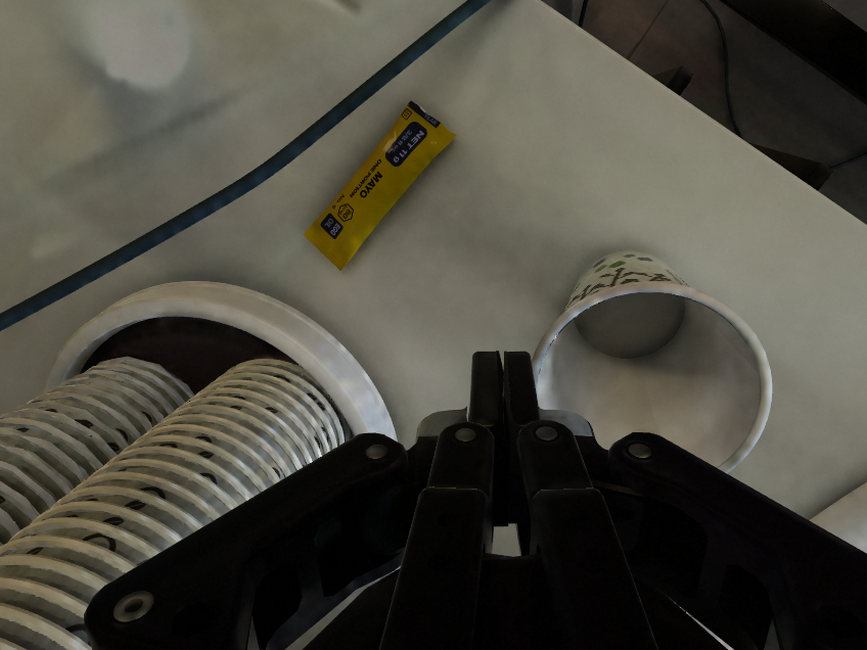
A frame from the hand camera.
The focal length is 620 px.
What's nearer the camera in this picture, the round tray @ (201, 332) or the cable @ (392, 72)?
cable
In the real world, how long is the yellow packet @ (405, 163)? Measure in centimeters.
9.8
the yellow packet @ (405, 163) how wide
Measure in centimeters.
2.6
